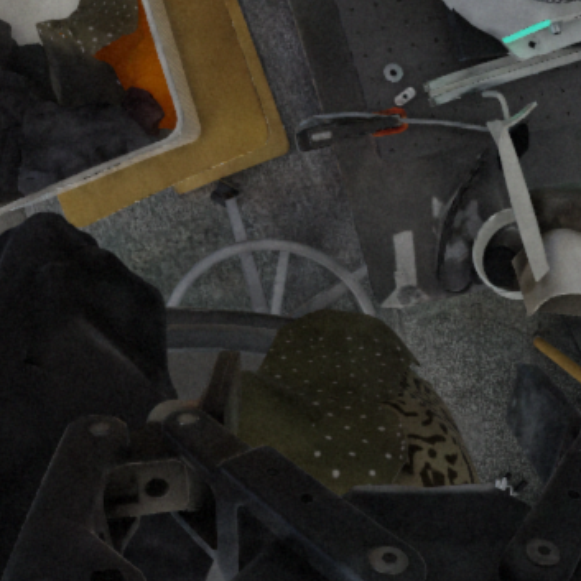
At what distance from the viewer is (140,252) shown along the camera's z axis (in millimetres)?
1428

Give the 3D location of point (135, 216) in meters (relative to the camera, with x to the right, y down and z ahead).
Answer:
(-0.414, -0.201, 1.403)

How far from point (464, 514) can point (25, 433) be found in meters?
0.23

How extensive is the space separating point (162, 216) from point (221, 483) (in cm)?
136.8

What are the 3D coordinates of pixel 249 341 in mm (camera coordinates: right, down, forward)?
(-40, 50, 524)

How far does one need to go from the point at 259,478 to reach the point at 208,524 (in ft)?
0.11

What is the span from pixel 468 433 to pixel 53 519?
1.64 m

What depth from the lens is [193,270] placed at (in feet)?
3.81

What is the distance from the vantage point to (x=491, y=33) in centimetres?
45.0

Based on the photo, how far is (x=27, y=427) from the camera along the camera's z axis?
0.25 metres

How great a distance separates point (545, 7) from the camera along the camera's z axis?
1.194 ft

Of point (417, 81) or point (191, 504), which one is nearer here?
point (191, 504)

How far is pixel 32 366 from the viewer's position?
241 mm

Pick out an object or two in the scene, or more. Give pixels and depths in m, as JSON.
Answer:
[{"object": "black cloth", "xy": [18, 122], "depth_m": 0.623}, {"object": "dark green dotted cloth", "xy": [109, 22], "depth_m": 0.577}]

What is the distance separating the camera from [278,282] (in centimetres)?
117.7

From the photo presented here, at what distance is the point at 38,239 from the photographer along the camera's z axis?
0.30 meters

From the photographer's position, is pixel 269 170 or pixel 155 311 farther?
pixel 269 170

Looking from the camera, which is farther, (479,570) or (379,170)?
(379,170)
